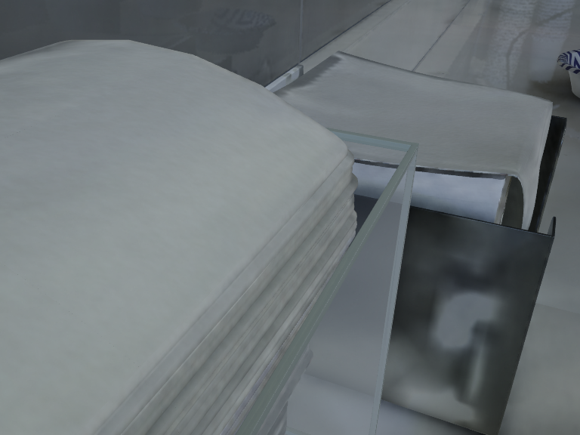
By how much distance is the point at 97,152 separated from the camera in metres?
0.094

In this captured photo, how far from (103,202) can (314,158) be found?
0.160 feet

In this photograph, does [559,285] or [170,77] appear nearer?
[170,77]

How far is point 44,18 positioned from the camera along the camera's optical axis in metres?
0.202

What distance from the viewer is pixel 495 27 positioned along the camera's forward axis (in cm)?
103.7

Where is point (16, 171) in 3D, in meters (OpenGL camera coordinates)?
(-0.039, 0.007, -0.084)

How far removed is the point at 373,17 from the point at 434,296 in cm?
41.5

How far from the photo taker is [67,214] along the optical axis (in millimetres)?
80

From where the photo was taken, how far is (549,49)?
2.997ft

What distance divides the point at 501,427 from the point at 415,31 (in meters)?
0.582

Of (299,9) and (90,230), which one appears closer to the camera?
(90,230)

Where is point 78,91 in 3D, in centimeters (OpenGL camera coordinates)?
(-4.0, 2.4, -10.9)

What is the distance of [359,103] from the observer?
0.983 feet

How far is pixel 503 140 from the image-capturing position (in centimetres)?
26.2

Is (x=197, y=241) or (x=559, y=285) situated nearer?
(x=197, y=241)

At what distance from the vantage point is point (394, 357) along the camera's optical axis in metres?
0.278

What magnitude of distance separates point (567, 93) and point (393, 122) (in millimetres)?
546
